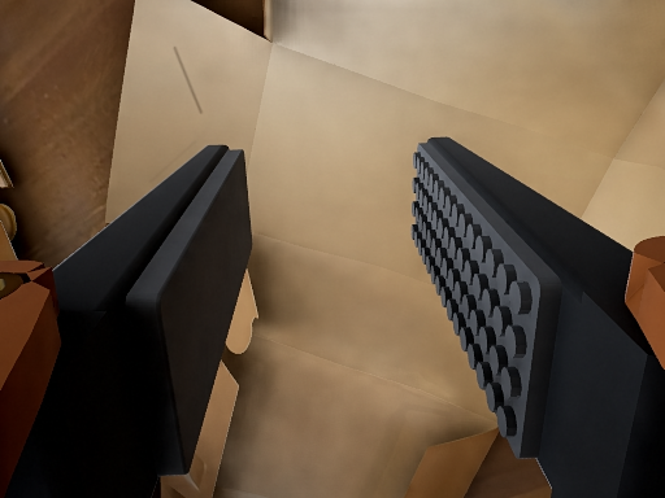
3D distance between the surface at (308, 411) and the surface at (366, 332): 46 millimetres
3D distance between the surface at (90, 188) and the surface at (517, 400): 196 millimetres
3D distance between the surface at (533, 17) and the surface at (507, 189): 111 millimetres
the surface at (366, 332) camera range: 214 millimetres
